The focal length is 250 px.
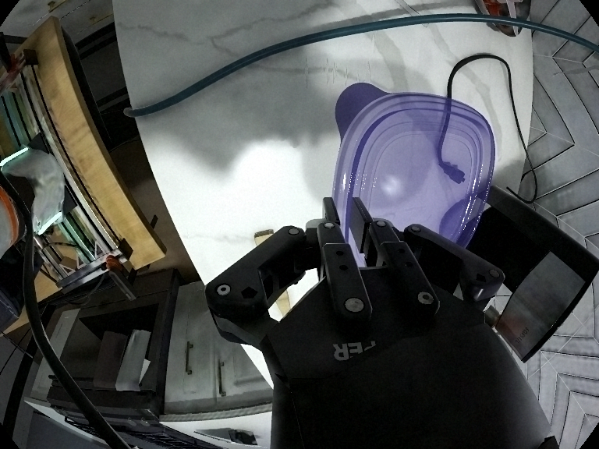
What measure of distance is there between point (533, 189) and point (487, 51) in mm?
301

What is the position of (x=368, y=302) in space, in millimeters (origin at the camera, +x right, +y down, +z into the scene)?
(22, 25, 74)

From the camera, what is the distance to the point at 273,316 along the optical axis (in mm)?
382

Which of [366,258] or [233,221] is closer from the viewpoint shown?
[366,258]

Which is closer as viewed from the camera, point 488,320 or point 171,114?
point 171,114

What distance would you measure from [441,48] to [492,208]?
255mm

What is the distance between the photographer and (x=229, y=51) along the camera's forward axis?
0.19 metres

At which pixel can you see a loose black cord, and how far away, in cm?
(449, 87), 24.5 cm

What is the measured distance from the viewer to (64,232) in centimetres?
35.9

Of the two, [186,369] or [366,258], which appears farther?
[186,369]

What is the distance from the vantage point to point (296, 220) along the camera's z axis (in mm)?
300

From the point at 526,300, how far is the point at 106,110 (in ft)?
4.84

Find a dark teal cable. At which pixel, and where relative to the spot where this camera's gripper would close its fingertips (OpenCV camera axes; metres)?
(220, 75), offset (-0.093, -0.112, 0.000)

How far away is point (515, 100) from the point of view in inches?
10.84

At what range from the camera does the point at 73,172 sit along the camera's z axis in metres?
0.33

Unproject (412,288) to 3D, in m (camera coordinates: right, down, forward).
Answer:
(0.039, 0.022, 0.078)

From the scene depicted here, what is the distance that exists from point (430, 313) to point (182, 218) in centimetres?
26.5

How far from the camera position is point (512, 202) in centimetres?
30.0

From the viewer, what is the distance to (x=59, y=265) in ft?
1.27
